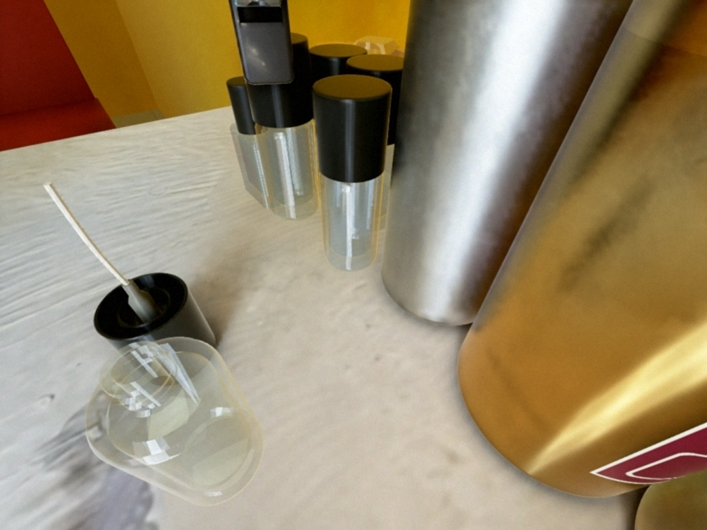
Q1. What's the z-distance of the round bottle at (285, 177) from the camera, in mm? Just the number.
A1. 177

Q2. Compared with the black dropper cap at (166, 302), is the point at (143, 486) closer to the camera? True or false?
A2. true

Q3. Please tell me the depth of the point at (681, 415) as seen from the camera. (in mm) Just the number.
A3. 63

